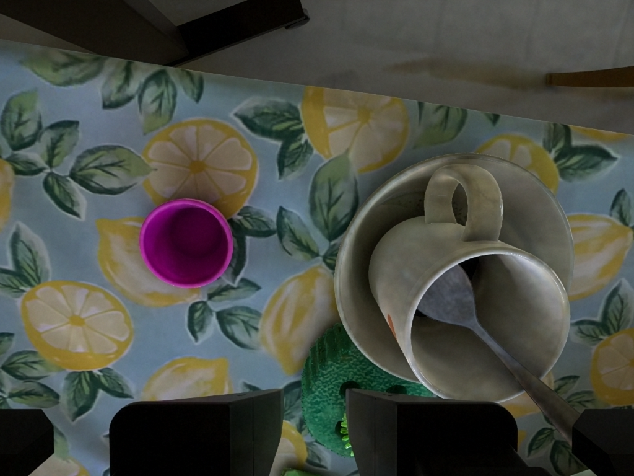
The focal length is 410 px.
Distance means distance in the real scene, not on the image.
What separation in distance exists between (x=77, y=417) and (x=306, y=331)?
195 millimetres

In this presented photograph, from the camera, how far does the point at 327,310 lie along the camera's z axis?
0.315 metres

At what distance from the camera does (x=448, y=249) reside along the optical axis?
0.660 feet

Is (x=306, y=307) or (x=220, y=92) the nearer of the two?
(x=220, y=92)

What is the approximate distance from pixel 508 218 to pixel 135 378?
0.991ft

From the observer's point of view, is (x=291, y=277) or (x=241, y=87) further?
(x=291, y=277)

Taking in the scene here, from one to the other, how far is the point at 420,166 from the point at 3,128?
270 millimetres

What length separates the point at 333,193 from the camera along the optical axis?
29.3cm

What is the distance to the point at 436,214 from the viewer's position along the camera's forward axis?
0.258 metres

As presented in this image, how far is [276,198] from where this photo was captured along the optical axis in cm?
29.2

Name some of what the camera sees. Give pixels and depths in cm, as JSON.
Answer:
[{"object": "chair", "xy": [562, 79], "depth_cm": 94.3}, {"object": "purple cup", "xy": [192, 230], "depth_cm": 28.9}, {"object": "spoon", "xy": [445, 304], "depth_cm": 25.6}]

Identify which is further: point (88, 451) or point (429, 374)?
point (88, 451)

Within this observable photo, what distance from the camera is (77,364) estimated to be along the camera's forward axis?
0.313 metres

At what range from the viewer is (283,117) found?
277mm

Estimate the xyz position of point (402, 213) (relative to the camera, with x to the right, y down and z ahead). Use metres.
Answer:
(0.061, -0.017, 0.291)

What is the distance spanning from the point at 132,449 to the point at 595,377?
38.0 cm

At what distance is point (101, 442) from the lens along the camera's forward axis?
331 millimetres

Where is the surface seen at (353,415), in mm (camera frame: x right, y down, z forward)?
(13, 63, 144)
